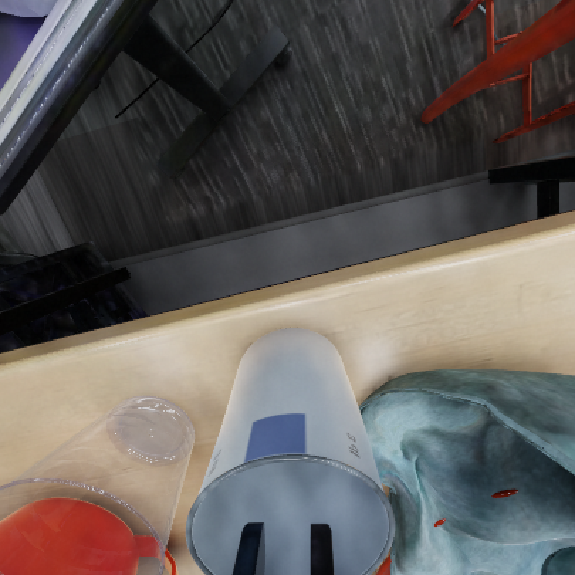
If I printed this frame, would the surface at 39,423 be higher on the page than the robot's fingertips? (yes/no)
Yes.
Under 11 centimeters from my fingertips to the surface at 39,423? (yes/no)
No.
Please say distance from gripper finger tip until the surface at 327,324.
Approx. 4 inches.
